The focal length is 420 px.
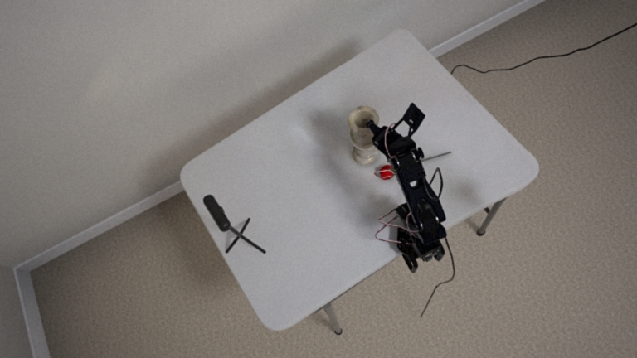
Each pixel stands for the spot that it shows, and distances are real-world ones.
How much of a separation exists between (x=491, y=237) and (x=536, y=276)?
0.23 metres

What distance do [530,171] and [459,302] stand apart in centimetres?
82.7

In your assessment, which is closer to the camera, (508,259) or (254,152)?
(254,152)

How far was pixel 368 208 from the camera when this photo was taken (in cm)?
111.8

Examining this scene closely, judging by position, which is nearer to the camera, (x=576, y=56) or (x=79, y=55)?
(x=79, y=55)

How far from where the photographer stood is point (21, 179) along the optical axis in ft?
4.86

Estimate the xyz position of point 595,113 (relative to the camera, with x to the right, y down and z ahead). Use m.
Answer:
(1.289, -0.306, 1.963)

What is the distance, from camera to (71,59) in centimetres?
118.4

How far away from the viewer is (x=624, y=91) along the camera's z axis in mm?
1984

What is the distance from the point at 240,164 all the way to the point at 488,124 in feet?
2.29

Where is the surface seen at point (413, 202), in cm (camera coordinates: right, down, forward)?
(18.7, 4.6, 83.0)

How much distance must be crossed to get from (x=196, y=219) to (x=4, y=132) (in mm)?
879

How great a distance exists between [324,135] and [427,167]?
30.0cm

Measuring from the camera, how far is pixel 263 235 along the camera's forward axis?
1.12m

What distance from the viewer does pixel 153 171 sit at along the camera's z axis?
1823mm

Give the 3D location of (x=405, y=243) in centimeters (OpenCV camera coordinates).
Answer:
(21.0, 15.6, 102.5)

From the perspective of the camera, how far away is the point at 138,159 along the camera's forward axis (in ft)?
5.61

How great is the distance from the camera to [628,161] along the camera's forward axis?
6.122 feet

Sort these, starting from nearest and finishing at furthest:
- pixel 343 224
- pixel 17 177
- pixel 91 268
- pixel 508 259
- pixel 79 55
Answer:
pixel 343 224, pixel 79 55, pixel 17 177, pixel 508 259, pixel 91 268

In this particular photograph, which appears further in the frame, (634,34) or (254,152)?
(634,34)

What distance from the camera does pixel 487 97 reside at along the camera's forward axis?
6.741 feet

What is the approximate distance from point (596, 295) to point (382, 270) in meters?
0.85

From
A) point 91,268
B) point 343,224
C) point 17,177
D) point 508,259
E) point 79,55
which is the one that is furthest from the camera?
point 91,268
